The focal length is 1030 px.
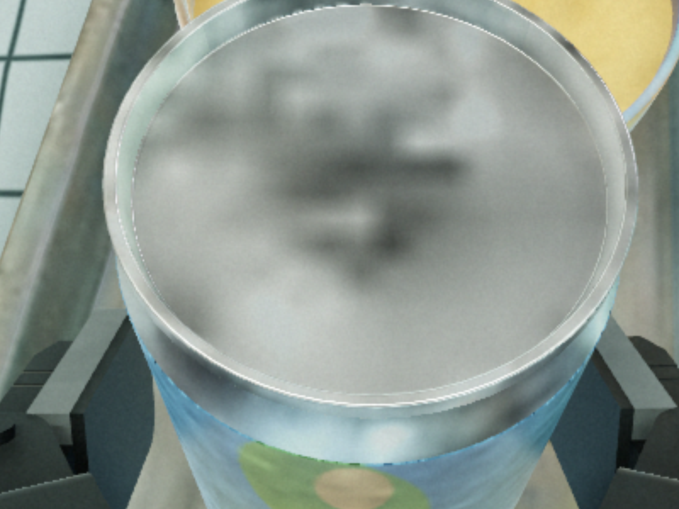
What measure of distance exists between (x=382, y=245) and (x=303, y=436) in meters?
0.02

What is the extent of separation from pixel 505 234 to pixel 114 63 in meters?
0.20

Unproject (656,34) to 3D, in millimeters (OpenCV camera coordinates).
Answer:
(71, -49, 230)

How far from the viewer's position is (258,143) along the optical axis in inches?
4.11

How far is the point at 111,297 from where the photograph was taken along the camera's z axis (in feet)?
0.84

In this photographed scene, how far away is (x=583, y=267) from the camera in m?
0.10

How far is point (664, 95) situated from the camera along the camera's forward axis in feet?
0.94

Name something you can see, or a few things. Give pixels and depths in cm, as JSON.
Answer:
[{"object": "light blue drink can", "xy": [382, 343], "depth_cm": 9.3}]

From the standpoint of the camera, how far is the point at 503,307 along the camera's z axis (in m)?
0.10

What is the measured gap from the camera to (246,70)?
109mm

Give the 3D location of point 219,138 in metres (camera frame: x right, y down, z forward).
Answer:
(-0.012, -0.012, 0.105)

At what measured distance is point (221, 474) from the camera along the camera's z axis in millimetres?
116

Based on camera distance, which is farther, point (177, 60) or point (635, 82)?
point (635, 82)

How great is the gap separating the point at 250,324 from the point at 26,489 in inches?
0.95

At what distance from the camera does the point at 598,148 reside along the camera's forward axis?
10.4 cm

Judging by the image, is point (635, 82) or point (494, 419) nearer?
point (494, 419)

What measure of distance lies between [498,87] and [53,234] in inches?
6.52
